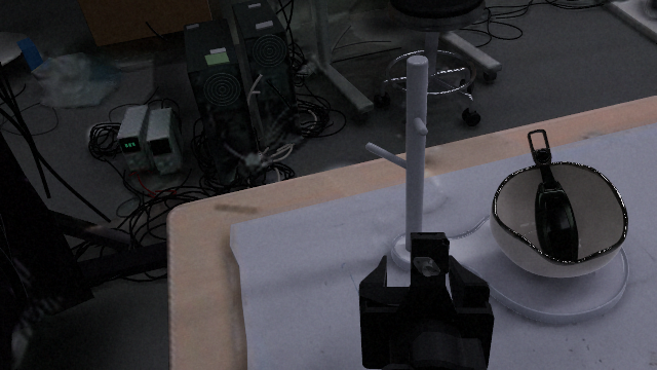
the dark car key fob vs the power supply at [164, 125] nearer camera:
the dark car key fob
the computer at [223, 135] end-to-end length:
0.55 m
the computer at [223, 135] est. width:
0.16 m
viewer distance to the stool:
1.69 m
